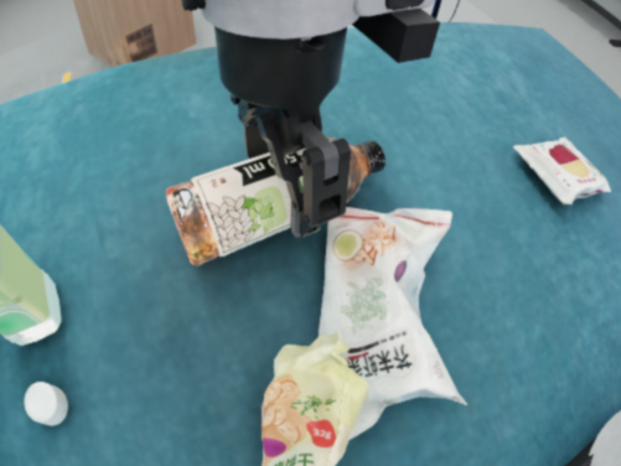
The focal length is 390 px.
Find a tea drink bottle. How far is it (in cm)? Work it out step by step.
Location: (247, 186)
Opposite edges: (218, 170), (247, 246)
Apparent span = √((247 − 218)² + (246 − 170)²) = 81 px
Real span ≈ 6.4 cm
Depth = focal length × real span ÷ apparent span = 390 × 6.4 ÷ 81 = 30.8 cm
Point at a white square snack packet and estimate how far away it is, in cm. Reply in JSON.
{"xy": [578, 180], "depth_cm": 37.9}
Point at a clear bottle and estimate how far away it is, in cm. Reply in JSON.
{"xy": [26, 296], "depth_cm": 22.3}
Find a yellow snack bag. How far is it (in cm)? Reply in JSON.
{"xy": [309, 439], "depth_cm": 18.6}
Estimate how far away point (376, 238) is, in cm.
28.5
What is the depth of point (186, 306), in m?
0.30
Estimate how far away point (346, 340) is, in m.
0.26
